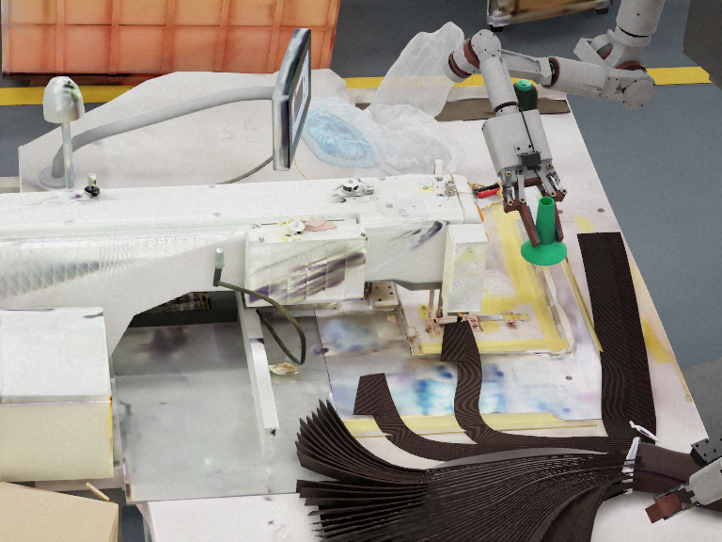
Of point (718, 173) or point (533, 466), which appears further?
point (718, 173)

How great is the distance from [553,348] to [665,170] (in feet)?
6.437

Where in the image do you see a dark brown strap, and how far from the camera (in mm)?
(611, 417), 3173 mm

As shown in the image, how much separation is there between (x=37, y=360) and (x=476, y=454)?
2.048 ft

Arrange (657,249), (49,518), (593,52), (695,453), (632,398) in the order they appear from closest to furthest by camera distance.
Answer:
(695,453)
(49,518)
(632,398)
(593,52)
(657,249)

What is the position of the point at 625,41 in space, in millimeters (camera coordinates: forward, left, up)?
(3559, -427, 369)

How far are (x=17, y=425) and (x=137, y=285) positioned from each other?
0.282 meters

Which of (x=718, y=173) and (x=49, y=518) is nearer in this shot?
(x=49, y=518)

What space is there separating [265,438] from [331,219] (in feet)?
1.055

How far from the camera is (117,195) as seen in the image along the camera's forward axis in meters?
3.095

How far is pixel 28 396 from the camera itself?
2.925 meters

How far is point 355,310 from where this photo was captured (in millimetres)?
3341

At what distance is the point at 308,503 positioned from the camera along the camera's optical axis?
297.0 cm

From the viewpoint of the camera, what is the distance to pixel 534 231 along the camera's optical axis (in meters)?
3.255

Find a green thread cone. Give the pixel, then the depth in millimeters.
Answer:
(544,217), 3239 millimeters

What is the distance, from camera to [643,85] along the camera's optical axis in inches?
140.67

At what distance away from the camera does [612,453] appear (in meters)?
3.081

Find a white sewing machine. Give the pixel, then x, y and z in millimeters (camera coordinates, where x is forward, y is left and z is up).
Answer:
(122,272), at (3072, 332, -2)

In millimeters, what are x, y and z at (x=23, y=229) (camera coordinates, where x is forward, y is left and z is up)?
(3026, 463, 57)

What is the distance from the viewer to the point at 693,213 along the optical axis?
503.0cm
